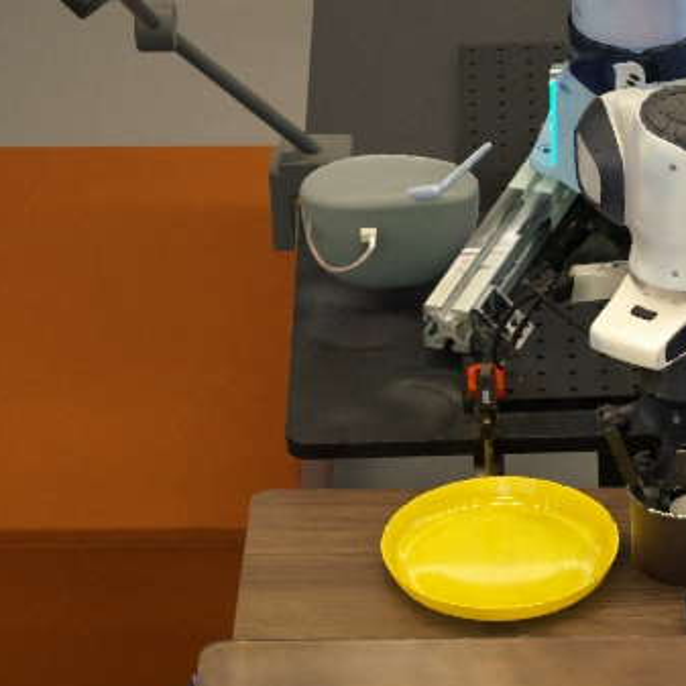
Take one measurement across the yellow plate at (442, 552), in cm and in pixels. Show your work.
Physical size ≈ 18.2 cm
Opposite edges: (381, 548), (616, 548)
Size in pixels = 616 - 381 = 235 px
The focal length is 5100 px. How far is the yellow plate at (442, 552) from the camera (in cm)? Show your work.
Distance from the camera = focal length × physical size / size in pixels = 5100 × 18.2 / 235 = 395.0 cm
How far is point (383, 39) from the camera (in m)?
4.620
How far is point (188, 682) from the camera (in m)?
4.828
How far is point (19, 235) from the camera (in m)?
5.178
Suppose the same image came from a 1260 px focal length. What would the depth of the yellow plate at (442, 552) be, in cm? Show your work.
Distance from the camera = focal length × physical size / size in pixels = 1260 × 18.2 / 235 = 97.6 cm
